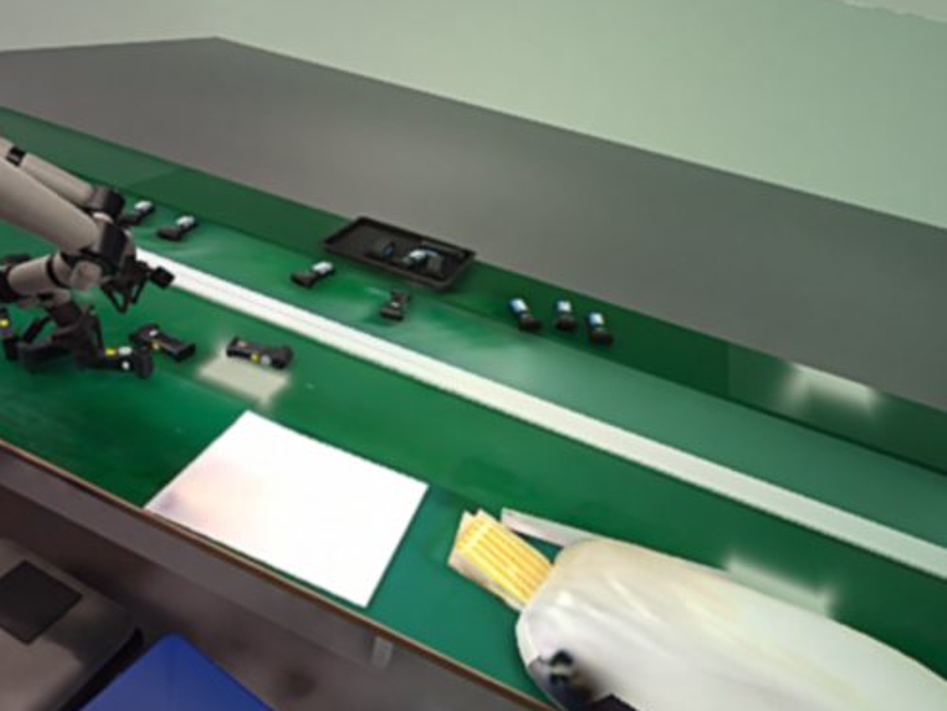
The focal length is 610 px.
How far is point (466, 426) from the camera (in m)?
1.49
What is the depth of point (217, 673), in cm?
113.9
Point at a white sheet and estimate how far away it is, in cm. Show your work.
Position in the image: (294, 491)
Opposite edges: (197, 457), (396, 546)
Size in pixels = √((396 − 197)² + (546 − 457)²) = 218 px
Actual size ≈ 43.9 cm
Depth = focal length × actual size / size in pixels = 610 × 43.9 / 218 = 122.8 cm
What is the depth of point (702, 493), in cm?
143.5
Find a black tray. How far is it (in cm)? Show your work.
Position in the image: (353, 238)
Opposite edges: (335, 231), (461, 272)
Size in pixels = √((461 − 335)² + (272 − 231)²) = 133 px
Actual size ≈ 48.2 cm
Depth = focal length × actual size / size in pixels = 610 × 48.2 / 133 = 221.1 cm
